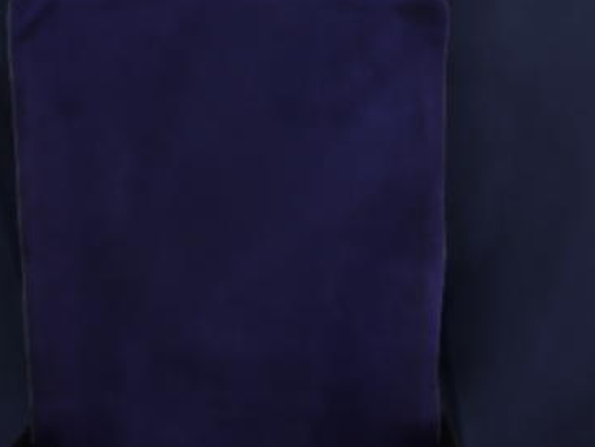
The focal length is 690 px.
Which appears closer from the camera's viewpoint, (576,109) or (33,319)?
(33,319)

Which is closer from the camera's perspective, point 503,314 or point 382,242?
point 382,242

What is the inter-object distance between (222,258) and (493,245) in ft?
0.225

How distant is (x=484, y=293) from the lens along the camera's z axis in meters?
0.132

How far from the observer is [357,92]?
7.6 cm

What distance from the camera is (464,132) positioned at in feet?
0.415

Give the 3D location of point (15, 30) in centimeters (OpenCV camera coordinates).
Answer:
(-3.1, -2.1, 7.6)

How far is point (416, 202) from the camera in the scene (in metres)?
0.078

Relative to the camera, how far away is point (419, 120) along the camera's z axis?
0.251 ft

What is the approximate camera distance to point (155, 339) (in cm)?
8.1

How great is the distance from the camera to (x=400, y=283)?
0.261 ft

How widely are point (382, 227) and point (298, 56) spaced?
0.021 meters

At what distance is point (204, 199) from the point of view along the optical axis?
78 millimetres

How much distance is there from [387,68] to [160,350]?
0.136 ft

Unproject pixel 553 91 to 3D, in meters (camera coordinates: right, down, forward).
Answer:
(0.046, -0.024, 0.124)

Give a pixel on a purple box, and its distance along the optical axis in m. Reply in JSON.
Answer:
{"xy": [296, 153], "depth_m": 0.077}
